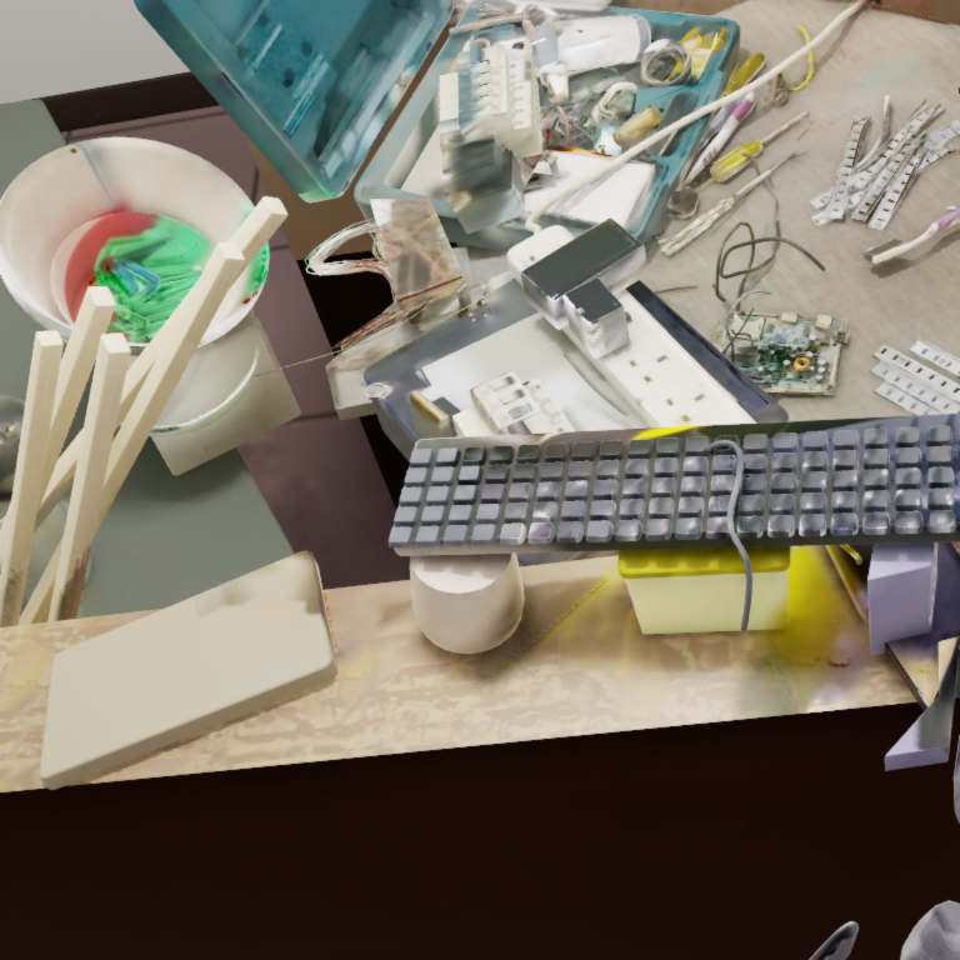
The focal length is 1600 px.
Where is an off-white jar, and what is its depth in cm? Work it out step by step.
Pixel: (444, 586)
Edge pixels: (412, 605), (523, 602)
Size in pixels = √((523 − 412)² + (605 − 602)²) = 111 px
Actual size ≈ 8.0 cm
Distance from the camera = focal length × actual size / size in pixels = 1600 × 8.0 / 111 = 115.3 cm
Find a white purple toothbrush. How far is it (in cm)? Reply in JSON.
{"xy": [896, 249], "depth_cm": 146.6}
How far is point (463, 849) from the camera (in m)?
1.242
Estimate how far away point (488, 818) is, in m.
1.201
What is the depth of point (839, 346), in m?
1.434
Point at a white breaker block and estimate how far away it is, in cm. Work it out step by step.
Pixel: (490, 96)
Edge pixels: (440, 101), (539, 101)
Size in pixels = 539 − 440 = 99 px
Actual size ≈ 10.1 cm
Distance from the camera = focal length × actual size / size in pixels = 1600 × 10.1 / 99 = 163.2 cm
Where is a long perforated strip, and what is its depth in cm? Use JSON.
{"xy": [894, 168], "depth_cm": 156.1}
